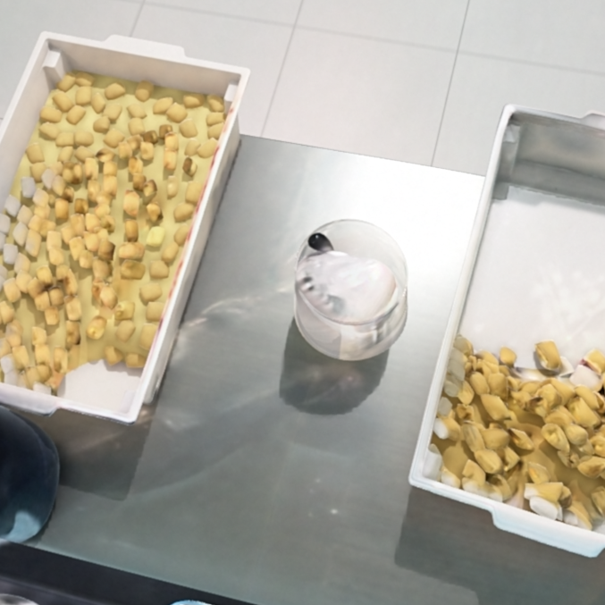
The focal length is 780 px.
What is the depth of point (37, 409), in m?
0.90
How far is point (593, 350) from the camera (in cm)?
94.7
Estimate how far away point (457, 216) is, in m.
1.03
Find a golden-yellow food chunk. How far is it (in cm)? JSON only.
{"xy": [550, 351], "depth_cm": 94.1}
